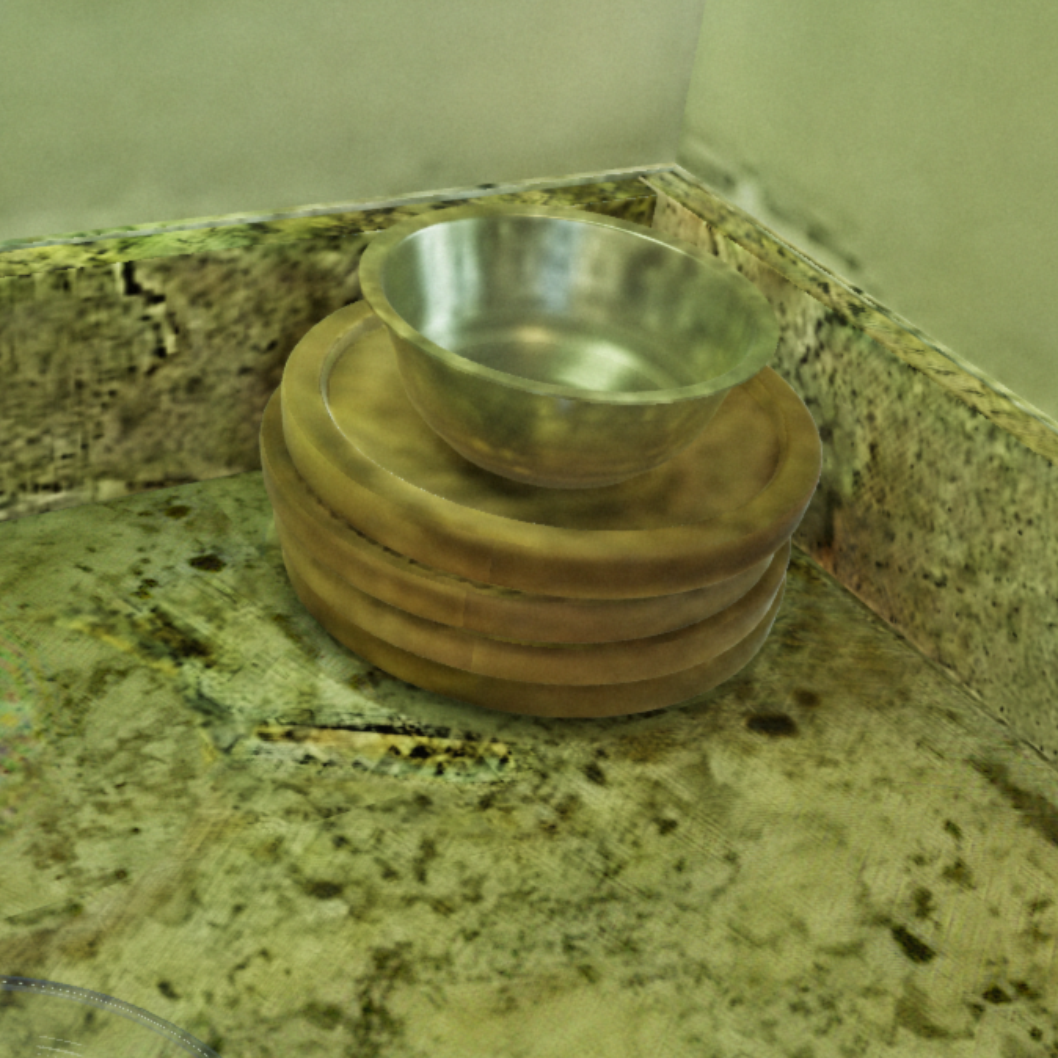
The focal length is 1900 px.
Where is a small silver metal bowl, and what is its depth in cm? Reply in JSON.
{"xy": [540, 330], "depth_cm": 68.6}
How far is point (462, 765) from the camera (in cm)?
62.1
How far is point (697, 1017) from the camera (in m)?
0.544
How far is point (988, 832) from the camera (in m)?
0.634
